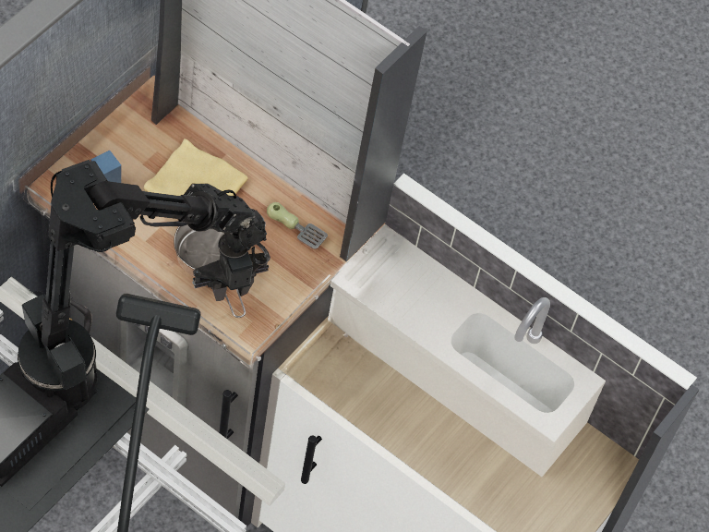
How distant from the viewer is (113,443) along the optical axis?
93.39 inches

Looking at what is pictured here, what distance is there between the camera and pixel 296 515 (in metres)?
2.86

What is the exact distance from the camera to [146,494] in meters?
2.37

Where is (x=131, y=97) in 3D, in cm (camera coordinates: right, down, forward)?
(-31.3, -23.6, 266.8)

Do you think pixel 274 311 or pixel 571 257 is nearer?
pixel 274 311

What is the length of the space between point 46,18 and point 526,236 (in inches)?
46.42

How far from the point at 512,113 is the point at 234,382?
109.8 cm

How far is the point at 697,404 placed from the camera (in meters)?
3.20

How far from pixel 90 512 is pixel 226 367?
0.53 meters

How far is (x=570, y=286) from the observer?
329.7 centimetres

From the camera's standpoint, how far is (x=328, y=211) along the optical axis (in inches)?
102.40

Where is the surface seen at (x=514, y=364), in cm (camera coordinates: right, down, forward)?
(21.6, 13.3, 257.1)

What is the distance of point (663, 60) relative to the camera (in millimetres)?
3592

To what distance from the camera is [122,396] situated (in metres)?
2.40

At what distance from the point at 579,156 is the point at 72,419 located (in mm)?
1370

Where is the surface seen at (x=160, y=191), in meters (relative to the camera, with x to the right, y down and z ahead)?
(-0.263, -0.101, 2.576)

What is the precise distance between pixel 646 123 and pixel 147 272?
1310mm

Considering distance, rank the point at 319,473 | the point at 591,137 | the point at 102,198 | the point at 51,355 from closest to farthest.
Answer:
1. the point at 102,198
2. the point at 51,355
3. the point at 319,473
4. the point at 591,137

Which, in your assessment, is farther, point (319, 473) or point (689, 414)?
point (689, 414)

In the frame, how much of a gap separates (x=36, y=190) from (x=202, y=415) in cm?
41.4

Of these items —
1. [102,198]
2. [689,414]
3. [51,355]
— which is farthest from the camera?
[689,414]

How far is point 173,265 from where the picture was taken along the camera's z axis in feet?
8.29

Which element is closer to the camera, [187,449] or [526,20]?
[187,449]
